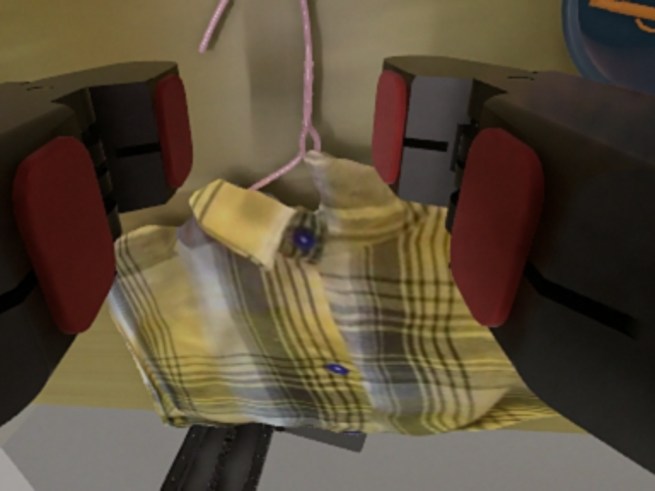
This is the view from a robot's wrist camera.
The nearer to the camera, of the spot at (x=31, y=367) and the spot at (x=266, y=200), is the spot at (x=31, y=367).
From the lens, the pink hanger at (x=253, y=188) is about 25.7 cm away.
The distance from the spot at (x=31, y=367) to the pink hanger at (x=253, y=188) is 20.0 cm.
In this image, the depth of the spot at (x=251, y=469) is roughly 69.0 cm.
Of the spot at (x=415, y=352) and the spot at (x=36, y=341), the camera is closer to the spot at (x=36, y=341).
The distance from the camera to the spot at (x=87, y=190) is 7.9 cm.
